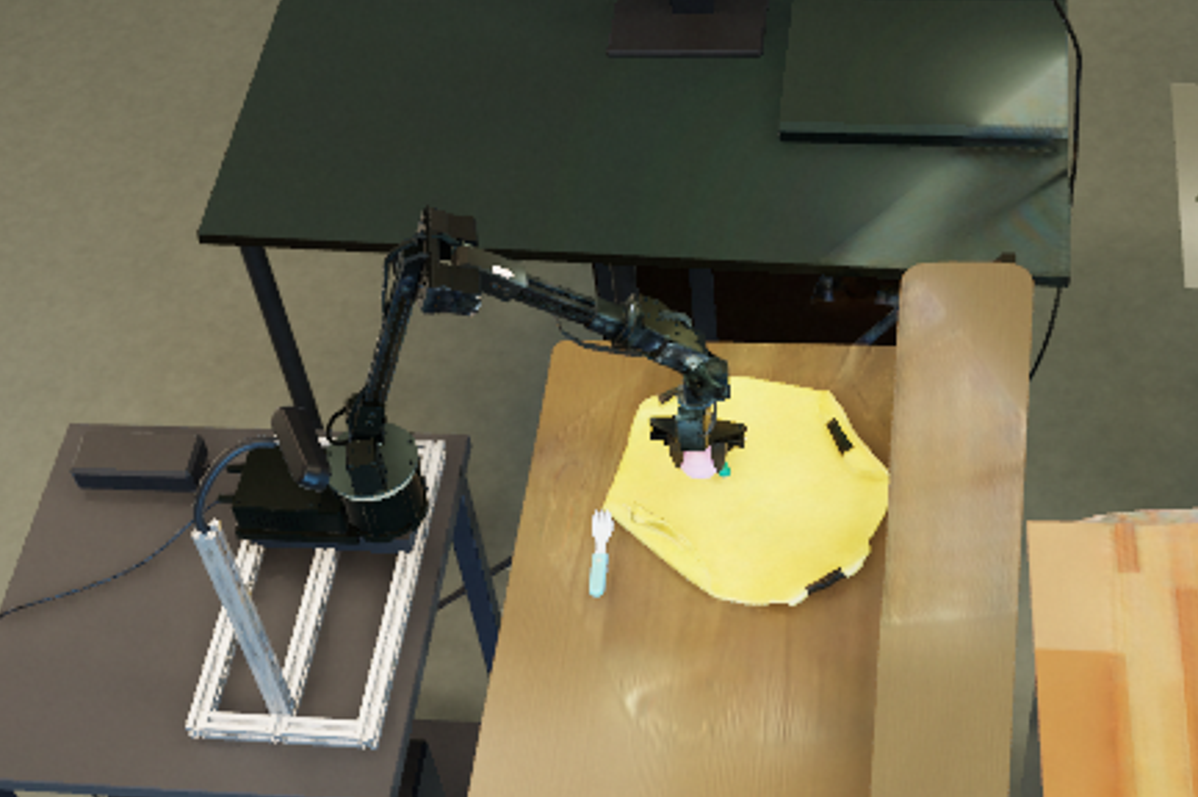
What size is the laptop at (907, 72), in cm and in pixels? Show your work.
Physical span ≈ 36.3 cm
Opposite edges: (785, 71), (1067, 75)
Span in the image = √((1067 − 785)² + (75 − 71)²) = 282 px
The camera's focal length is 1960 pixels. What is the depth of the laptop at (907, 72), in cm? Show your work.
Distance from the camera = focal length × physical span ÷ span in the image = 1960 × 36.3 ÷ 282 = 252.3 cm
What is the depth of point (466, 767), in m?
2.610
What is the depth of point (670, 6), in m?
2.721
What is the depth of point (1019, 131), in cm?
247.9
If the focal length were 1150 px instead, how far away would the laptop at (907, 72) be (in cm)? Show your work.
Distance from the camera = focal length × physical span ÷ span in the image = 1150 × 36.3 ÷ 282 = 148.0 cm
